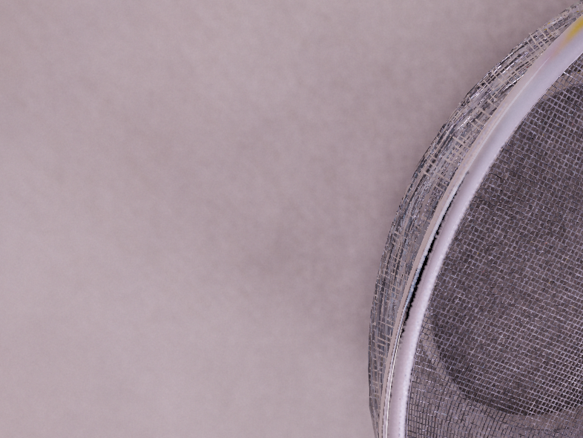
Q1. Between the spot at <196, 252> and the large silver container near <446, 194>, what's the distance?
A1. approximately 0.091 m

Q2. Between the spot at <34, 39> and the spot at <311, 5>, what's the distance?
A2. approximately 0.073 m

Q3. Between the spot at <276, 18> and the spot at <238, 35>, what's the distance?
A3. approximately 0.011 m

